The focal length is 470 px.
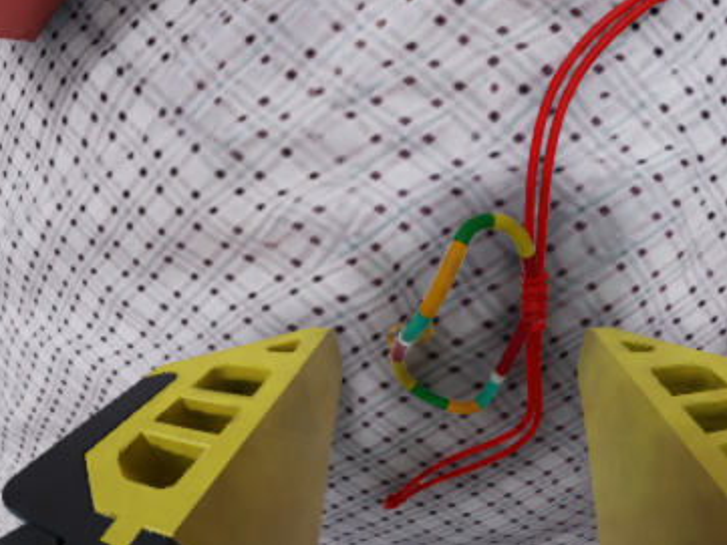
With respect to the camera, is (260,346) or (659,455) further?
(260,346)

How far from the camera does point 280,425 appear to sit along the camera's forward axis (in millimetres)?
70

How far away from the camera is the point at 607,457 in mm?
74

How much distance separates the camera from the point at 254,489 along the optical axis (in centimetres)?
6.0

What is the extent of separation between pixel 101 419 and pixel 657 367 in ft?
0.287

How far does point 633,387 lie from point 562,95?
53 millimetres

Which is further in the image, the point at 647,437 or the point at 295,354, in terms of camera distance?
the point at 295,354

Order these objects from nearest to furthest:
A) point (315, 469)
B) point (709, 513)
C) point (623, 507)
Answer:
1. point (709, 513)
2. point (623, 507)
3. point (315, 469)

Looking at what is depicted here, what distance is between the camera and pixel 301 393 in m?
0.079

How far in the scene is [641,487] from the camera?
0.058 metres

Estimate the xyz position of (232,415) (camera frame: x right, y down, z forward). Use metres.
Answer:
(-0.020, 0.022, 0.069)

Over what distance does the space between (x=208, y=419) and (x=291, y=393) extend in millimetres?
14

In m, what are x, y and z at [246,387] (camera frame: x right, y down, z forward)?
(-0.022, 0.021, 0.083)

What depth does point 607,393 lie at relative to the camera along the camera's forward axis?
0.076 meters

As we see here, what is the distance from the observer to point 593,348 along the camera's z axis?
0.084 m

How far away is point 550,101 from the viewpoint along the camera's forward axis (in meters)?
0.075
